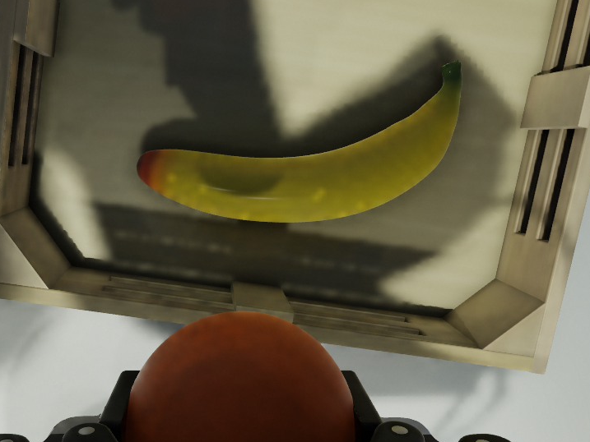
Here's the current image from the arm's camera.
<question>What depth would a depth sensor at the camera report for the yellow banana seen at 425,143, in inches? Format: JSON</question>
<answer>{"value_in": 11.1}</answer>
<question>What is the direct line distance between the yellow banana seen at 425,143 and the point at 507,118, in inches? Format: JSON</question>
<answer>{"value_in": 2.9}</answer>
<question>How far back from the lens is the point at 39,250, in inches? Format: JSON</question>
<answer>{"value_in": 10.3}</answer>
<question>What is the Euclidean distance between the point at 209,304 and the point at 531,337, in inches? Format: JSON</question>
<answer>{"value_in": 6.7}</answer>
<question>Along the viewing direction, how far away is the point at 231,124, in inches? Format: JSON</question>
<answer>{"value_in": 11.7}</answer>
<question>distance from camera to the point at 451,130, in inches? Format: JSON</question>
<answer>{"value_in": 11.4}</answer>
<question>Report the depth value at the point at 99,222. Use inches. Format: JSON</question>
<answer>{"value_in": 11.5}</answer>
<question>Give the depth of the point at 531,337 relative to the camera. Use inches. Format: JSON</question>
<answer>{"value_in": 11.6}</answer>
